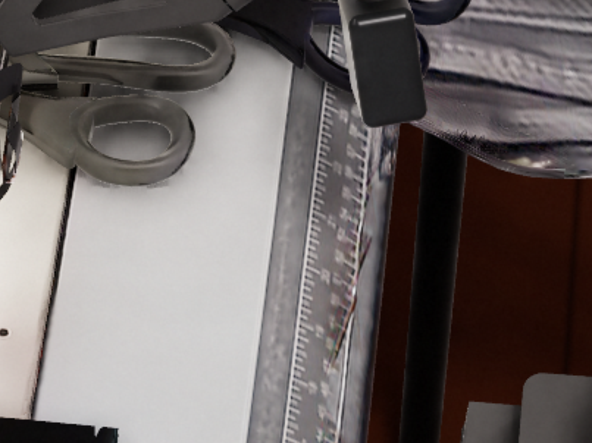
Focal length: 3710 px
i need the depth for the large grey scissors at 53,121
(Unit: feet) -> 4.6 feet
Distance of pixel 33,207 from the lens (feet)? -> 4.6 feet
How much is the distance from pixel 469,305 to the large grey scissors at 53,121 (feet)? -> 3.0 feet
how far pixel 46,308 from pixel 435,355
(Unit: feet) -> 2.5 feet
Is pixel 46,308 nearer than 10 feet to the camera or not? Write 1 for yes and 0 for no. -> 1
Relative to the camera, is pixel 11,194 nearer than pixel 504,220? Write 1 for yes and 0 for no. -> 1
